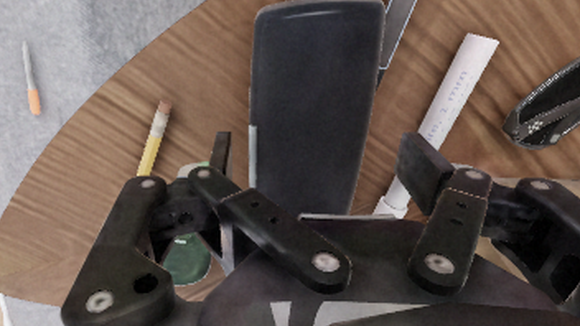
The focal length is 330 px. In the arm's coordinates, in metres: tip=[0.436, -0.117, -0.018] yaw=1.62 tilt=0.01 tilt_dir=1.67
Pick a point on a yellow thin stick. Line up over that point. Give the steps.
Yellow thin stick: pixel (163, 112)
Spot straight below the gripper: (302, 118)
Error right in the image ≈ -0.079 m
Error up in the image ≈ 0.006 m
Image right, in the arm's axes = (cos(yaw), sin(yaw)) = (cos(1.62), sin(1.62)) = (-0.049, 0.999)
Image up, in the arm's axes = (-sin(yaw), cos(yaw)) = (-0.999, -0.049)
Move = error right * image right + error up * image up = -0.079 * (-0.049, 0.999) + 0.006 * (-0.999, -0.049) = (-0.002, -0.079) m
Goal = tip + move = (0.436, -0.117) + (-0.002, -0.079) = (0.434, -0.196) m
Length of the move = sqrt((-0.002)^2 + (-0.079)^2) = 0.079 m
Lined up before moving (within 0.02 m)? 0.079 >= 0.02, so no
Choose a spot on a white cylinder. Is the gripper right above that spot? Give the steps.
White cylinder: pixel (468, 71)
Spot straight below the gripper: (302, 118)
Error right in the image ≈ 0.079 m
Error up in the image ≈ 0.030 m
Image right, in the arm's axes = (cos(yaw), sin(yaw)) = (cos(1.62), sin(1.62)) = (-0.049, 0.999)
Image up, in the arm's axes = (-sin(yaw), cos(yaw)) = (-0.999, -0.049)
Move = error right * image right + error up * image up = 0.079 * (-0.049, 0.999) + 0.030 * (-0.999, -0.049) = (-0.034, 0.077) m
Goal = tip + move = (0.436, -0.117) + (-0.034, 0.077) = (0.402, -0.040) m
Length of the move = sqrt((-0.034)^2 + 0.077^2) = 0.084 m
Lined up (within 0.02 m)? 0.084 >= 0.02, so no
